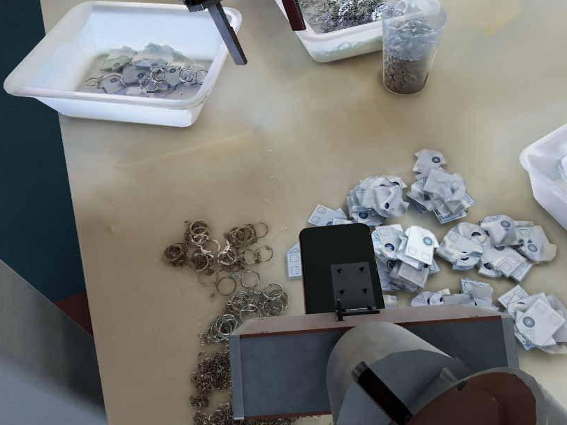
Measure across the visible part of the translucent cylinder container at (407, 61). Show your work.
True span ≈ 8.2 cm
Edges: (383, 46), (438, 46)
Apparent span = 438 - 383 = 55 px
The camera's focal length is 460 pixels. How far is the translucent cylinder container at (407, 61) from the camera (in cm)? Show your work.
Depth = focal length · true span / apparent span = 460 · 8.2 / 55 = 68.6 cm
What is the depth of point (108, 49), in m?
0.888
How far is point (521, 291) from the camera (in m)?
0.550
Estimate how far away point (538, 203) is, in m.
0.632
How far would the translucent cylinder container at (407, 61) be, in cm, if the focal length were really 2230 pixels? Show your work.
Depth = focal length · true span / apparent span = 2230 · 8.2 / 55 = 332.5 cm
